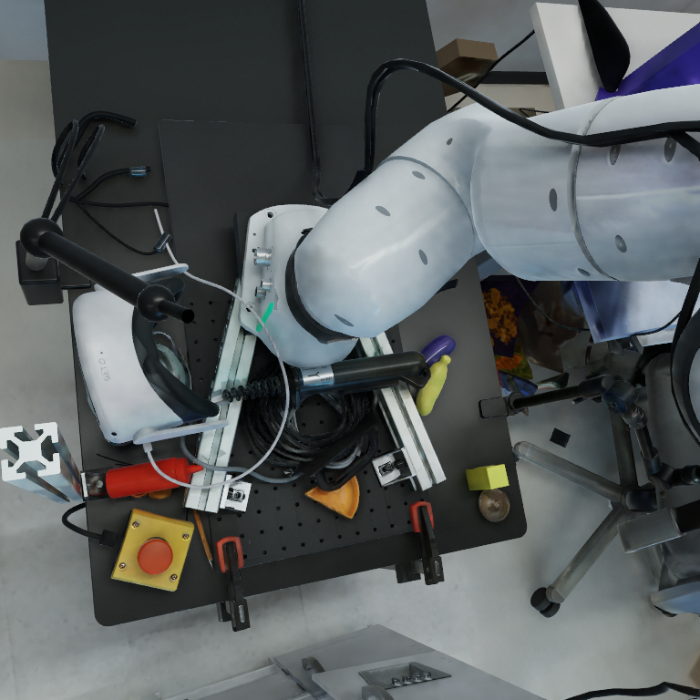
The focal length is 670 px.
**How long would a straight line from the yellow emergency stop box at column 149, row 558 to the headset at column 140, row 408 be? I need it in centimeters. Roughly is fine. Don't use digits.**
Sixteen centimetres

**Which object has the greater depth, the headset at column 140, row 408 or pixel column 138, row 663?**
Pixel column 138, row 663

**How far back is pixel column 548, row 505 relative to the yellow emergency stop box at column 149, row 558, as seen by the camera? I need it in centimeters. Roughly is fine. Don't use digits.**
One hundred twelve centimetres

**Work out how far pixel column 190, row 97 is from the camera's viewpoint. I need it in centimeters. Roughly is fine. Don't use digits.**
Ninety-six centimetres

